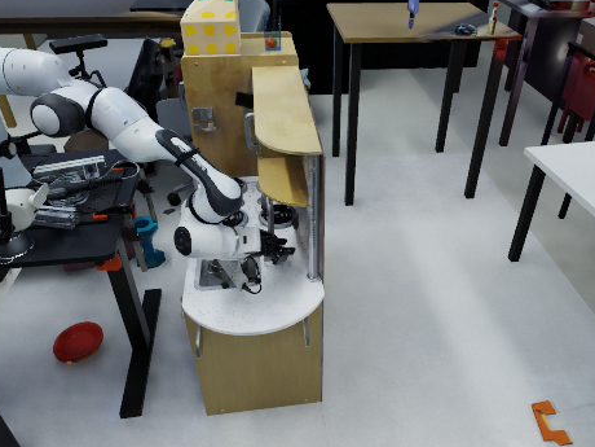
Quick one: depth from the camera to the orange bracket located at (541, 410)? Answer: 1.64 m
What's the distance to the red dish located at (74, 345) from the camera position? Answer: 1.94 m
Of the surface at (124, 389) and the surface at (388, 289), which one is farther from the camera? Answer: the surface at (388, 289)
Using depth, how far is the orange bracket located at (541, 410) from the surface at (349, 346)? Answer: 0.71 m
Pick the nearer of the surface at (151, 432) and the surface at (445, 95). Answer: the surface at (151, 432)
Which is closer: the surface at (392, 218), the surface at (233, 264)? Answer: the surface at (233, 264)
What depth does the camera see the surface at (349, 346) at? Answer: 1.91 m
